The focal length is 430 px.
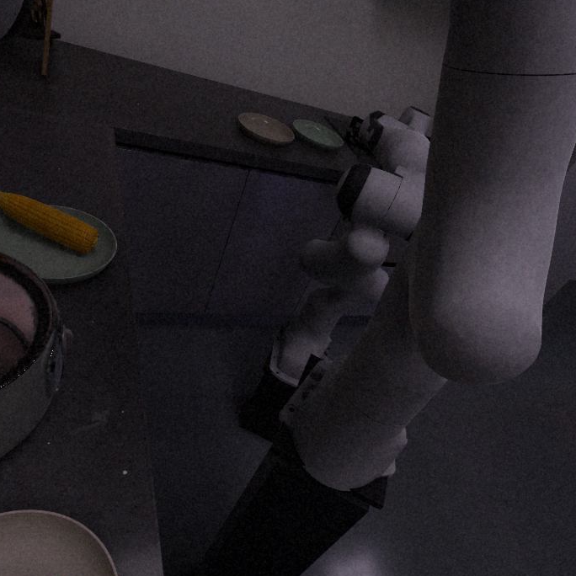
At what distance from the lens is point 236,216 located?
147.8 cm

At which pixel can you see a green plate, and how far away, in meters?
(326, 138), 1.652 meters

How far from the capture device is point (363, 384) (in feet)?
1.66

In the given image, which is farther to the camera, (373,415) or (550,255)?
(373,415)

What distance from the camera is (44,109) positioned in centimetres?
109.5

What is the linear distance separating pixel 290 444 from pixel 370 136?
29.62 inches

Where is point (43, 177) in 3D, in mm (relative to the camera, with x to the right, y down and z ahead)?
(-499, -226, 887)

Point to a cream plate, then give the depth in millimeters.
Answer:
(281,134), 1521 millimeters

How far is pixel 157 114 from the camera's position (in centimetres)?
130.4

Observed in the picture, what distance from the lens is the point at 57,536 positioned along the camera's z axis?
0.44m

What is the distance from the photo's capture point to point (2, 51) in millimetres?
1259

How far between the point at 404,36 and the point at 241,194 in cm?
106.7

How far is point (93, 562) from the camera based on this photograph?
43.2 cm

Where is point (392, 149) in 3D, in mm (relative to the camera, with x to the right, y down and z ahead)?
(212, -279, 877)

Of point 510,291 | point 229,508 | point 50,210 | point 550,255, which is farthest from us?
point 229,508

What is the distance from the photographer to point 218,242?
1533 mm

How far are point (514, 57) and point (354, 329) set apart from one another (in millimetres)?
1975

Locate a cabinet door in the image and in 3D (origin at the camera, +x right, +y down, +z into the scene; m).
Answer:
[304, 206], at (0.059, -0.288, 1.538)

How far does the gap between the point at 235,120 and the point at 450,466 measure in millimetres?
1579

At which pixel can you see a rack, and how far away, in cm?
(37,34), 128.1 cm

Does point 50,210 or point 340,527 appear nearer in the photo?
point 340,527
